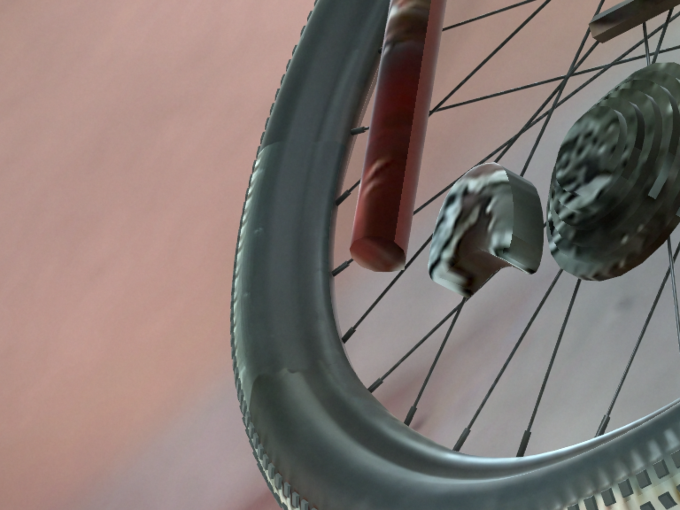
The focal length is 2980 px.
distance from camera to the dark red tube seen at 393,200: 1.60 m
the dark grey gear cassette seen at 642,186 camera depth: 1.42 m
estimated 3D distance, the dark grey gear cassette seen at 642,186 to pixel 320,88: 0.39 m
